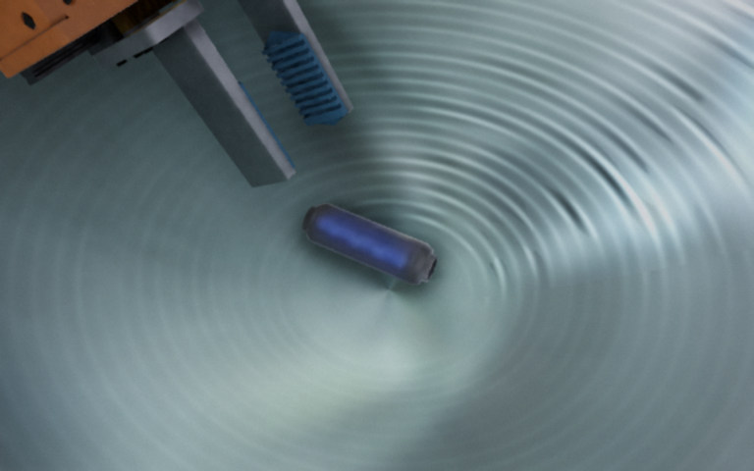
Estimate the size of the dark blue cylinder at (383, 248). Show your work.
Real size ≈ 6.9 cm
Endpoints: (305, 215), (433, 270)
Apparent size = √((433 - 305)² + (270 - 215)²) = 139 px
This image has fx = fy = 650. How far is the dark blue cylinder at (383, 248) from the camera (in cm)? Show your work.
Distance from the camera = focal length × real size / apparent size = 650 × 6.9 / 139 = 32.3 cm
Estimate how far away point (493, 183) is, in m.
0.344
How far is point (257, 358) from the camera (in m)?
0.270
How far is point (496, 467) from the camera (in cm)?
22.1
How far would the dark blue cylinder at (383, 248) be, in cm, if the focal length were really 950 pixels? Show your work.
Distance from the camera = focal length × real size / apparent size = 950 × 6.9 / 139 = 47.2 cm
